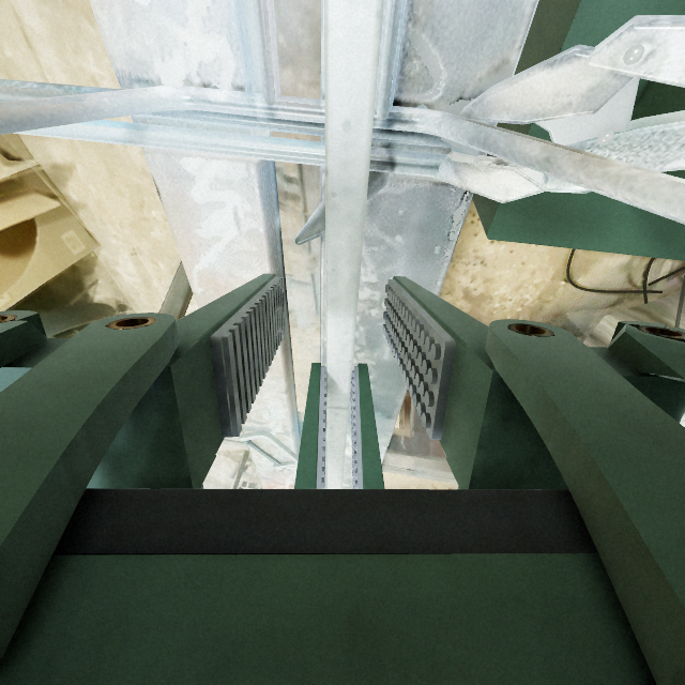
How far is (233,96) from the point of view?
169 millimetres

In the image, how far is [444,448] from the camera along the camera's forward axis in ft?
0.205

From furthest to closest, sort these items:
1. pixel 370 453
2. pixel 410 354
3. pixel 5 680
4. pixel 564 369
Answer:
pixel 370 453
pixel 410 354
pixel 564 369
pixel 5 680

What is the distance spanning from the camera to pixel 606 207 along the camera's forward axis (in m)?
0.717

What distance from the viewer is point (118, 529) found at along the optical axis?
21 mm

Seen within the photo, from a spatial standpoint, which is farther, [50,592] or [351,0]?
[351,0]

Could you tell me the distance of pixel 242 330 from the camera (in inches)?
2.61

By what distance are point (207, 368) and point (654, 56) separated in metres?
0.184

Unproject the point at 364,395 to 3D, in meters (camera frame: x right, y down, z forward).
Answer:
(0.010, 0.025, 0.152)

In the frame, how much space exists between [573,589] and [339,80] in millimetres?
100

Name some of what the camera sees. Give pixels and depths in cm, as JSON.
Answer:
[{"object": "grey metal bar", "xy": [346, 229], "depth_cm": 10.6}, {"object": "grey metal rail", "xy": [226, 139], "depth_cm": 19.0}]

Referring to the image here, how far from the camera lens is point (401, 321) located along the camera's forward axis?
92 mm

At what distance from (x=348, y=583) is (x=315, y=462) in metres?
0.122

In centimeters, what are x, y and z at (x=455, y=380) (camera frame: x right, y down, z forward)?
(2.0, 0.7, 5.8)

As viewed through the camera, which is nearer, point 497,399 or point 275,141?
point 497,399

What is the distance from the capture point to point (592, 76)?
128 mm

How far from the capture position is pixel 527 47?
0.697m

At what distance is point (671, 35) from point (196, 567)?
0.637 feet
